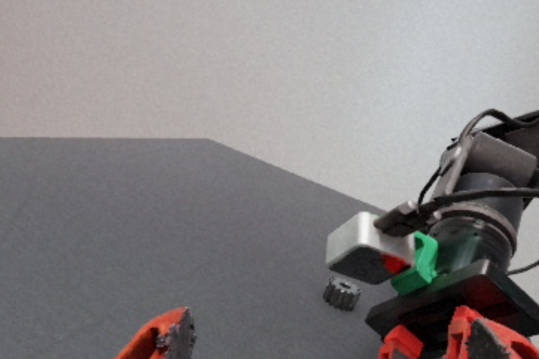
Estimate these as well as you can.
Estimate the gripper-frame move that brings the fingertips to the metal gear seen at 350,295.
The gripper should go 4.9 centimeters right, 23.3 centimeters down and 36.8 centimeters forward.
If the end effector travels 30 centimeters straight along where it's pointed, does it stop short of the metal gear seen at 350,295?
Yes.
